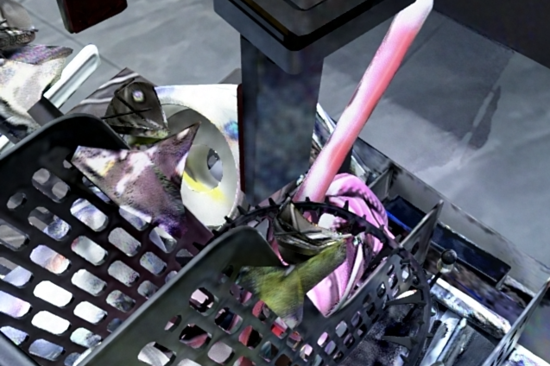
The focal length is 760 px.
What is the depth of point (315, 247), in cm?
29.5
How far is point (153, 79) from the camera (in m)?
1.652
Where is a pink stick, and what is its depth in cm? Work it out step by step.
Location: (405, 32)
Endpoints: (353, 94), (376, 106)
Span in the image = sqrt((376 - 353)**2 + (106 - 94)**2) = 26 px
Actual span ~ 1.6 cm
Distance from the camera = focal length * actual span / span in the image = 760 * 1.6 / 26 = 46.8 cm
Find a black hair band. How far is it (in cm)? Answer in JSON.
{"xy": [417, 340], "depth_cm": 42.3}
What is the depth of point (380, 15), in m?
0.158
